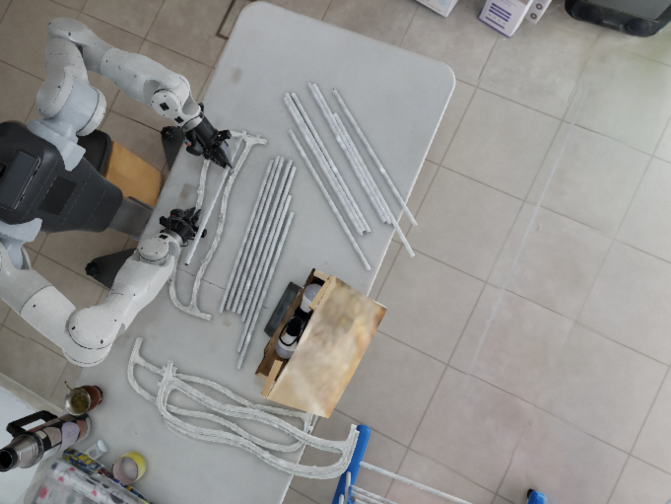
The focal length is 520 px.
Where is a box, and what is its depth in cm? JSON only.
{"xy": [349, 318], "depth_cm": 130.0}
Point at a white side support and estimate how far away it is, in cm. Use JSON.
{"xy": [345, 443], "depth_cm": 144.1}
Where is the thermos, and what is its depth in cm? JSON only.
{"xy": [47, 442], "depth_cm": 136.2}
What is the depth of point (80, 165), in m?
1.216
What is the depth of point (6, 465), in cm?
126.7
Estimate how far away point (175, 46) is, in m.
2.451
